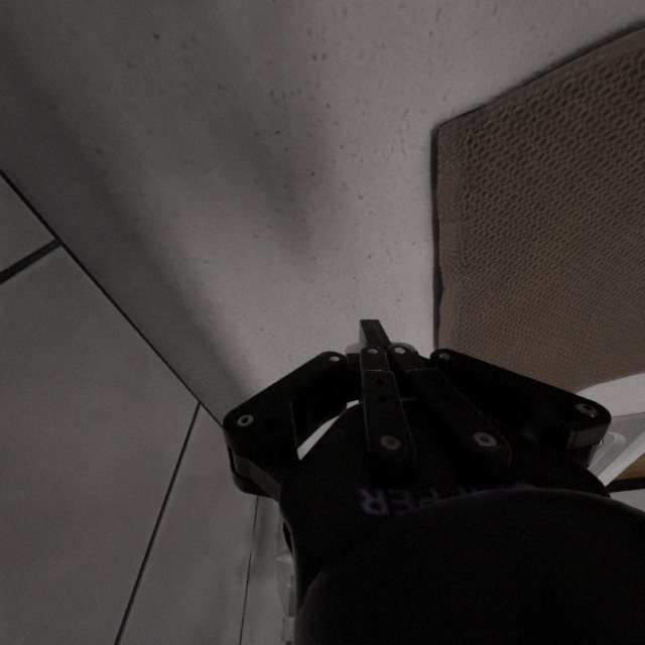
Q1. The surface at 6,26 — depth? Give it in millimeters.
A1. 135 mm

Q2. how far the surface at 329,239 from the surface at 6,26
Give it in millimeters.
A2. 191 mm

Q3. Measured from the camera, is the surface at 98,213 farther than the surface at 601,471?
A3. No

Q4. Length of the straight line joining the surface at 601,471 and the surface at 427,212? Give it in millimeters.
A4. 626 mm

